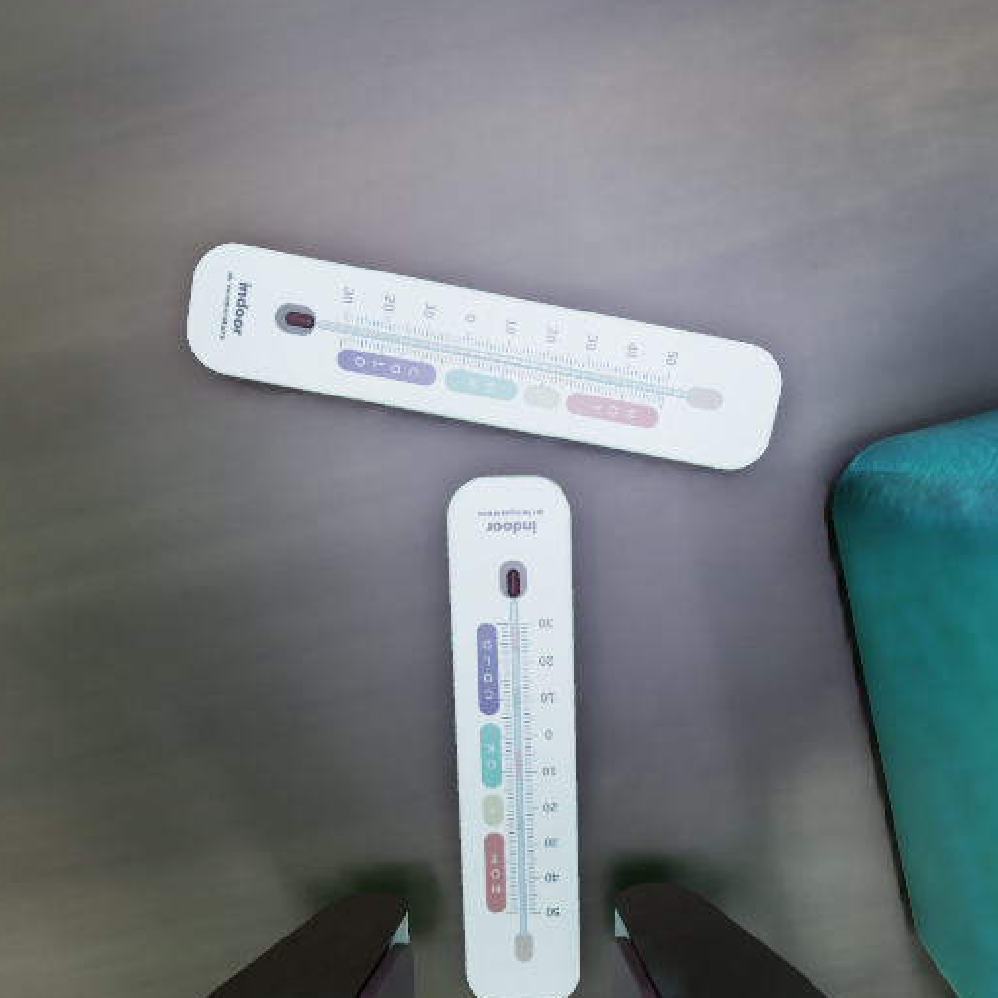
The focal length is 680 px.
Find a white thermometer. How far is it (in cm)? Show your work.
Pixel: (495, 633)
Opposite edges: (457, 742), (575, 739)
Span in the image = √((575 − 457)² + (742 − 739)²) = 118 px
Physical span ≈ 3.1 cm
Distance from the camera = focal length × physical span ÷ span in the image = 680 × 3.1 ÷ 118 = 17.9 cm
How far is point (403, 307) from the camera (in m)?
0.162
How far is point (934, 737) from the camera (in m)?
0.142
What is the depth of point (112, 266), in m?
0.169
